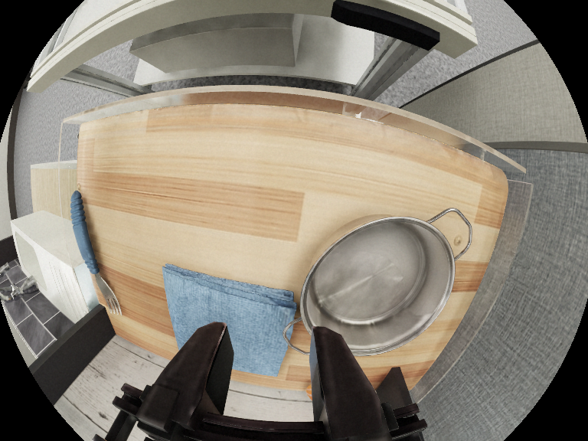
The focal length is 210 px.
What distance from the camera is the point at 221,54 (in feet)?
1.074

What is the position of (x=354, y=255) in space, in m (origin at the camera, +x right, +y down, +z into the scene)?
(0.038, 0.022, 0.129)

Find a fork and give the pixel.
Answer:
[87,247]

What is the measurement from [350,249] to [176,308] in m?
0.143

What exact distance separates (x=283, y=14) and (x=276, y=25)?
30mm

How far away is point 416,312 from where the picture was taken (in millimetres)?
124

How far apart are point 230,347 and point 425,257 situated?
0.437ft

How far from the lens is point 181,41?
25.3 centimetres

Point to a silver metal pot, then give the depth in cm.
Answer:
[402, 268], 13.1 cm

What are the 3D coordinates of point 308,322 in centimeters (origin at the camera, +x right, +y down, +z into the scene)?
(0.9, 6.0, 11.2)

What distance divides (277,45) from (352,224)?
0.380 m

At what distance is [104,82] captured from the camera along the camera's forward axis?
0.267 meters

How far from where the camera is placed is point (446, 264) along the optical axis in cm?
10.3

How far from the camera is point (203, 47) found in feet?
0.952

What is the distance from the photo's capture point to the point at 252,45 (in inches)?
11.62

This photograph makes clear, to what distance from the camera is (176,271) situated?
0.136 metres

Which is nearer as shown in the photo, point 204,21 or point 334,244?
point 334,244

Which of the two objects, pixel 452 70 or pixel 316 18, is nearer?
pixel 316 18

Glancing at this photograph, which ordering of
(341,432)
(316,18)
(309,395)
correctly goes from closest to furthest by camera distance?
(341,432)
(309,395)
(316,18)
